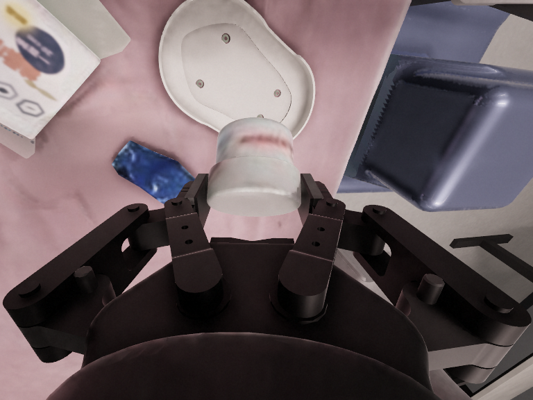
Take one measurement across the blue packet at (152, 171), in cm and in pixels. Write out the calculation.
True size ≈ 4.8 cm
Edge pixels: (141, 188), (163, 155)
Apparent size = √((163 - 141)² + (188 - 155)²) = 40 px
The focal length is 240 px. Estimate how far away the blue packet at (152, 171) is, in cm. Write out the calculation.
Distance = focal length × true size / apparent size = 240 × 4.8 / 40 = 28.8 cm
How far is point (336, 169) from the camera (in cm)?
34.9
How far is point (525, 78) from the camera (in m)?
0.392
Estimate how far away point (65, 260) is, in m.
0.080
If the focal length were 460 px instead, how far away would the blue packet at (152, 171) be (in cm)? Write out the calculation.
Distance = focal length × true size / apparent size = 460 × 4.8 / 40 = 55.2 cm
